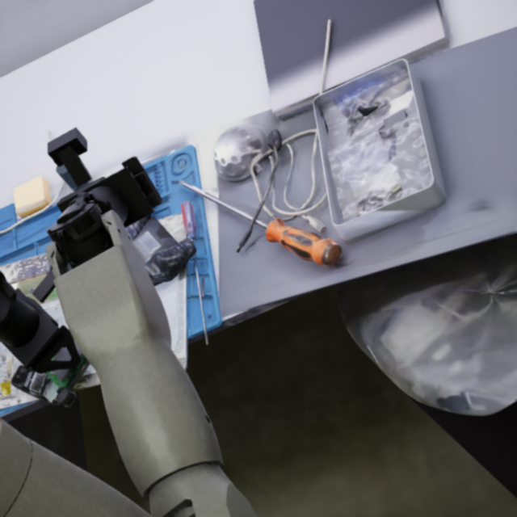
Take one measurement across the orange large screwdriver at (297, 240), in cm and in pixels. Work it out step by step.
Actual span ~ 3.2 cm
Endpoints: (292, 252), (302, 229)
Span in the image = sqrt((302 - 292)**2 + (252 - 229)**2) = 25 px
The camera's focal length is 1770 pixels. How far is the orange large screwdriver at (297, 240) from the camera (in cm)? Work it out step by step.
Depth = focal length * actual span / span in the image = 1770 * 3.2 / 25 = 226.6 cm
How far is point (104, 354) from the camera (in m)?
1.966
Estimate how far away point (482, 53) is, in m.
2.305
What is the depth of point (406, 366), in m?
2.404
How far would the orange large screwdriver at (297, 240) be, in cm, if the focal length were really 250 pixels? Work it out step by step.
Depth = focal length * actual span / span in the image = 250 * 3.2 / 25 = 32.0 cm
